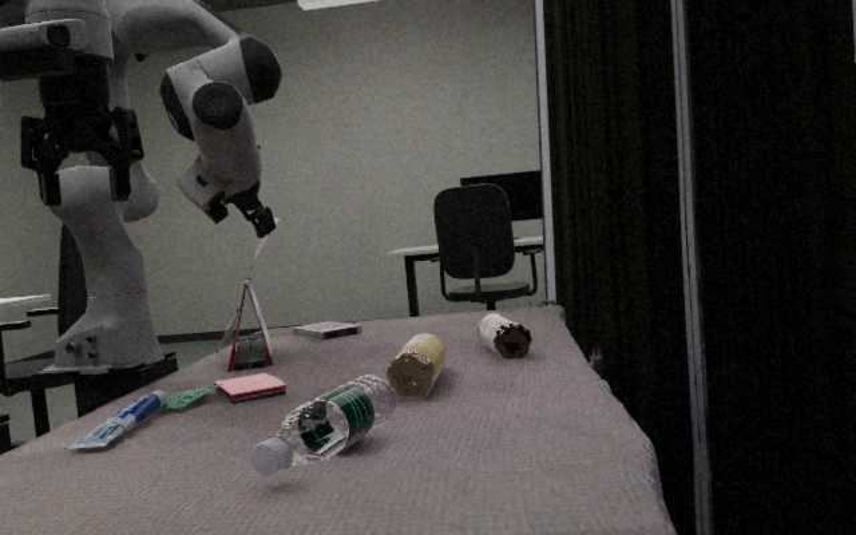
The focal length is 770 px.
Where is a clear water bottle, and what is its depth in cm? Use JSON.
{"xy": [345, 411], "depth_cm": 77.1}
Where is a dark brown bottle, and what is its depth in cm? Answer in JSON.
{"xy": [498, 339], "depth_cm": 119.2}
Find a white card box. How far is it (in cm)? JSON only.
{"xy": [343, 329], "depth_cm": 164.0}
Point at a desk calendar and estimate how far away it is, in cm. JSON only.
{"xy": [229, 333], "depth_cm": 149.1}
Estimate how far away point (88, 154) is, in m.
1.51
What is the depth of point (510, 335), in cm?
119.3
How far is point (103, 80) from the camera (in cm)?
87.8
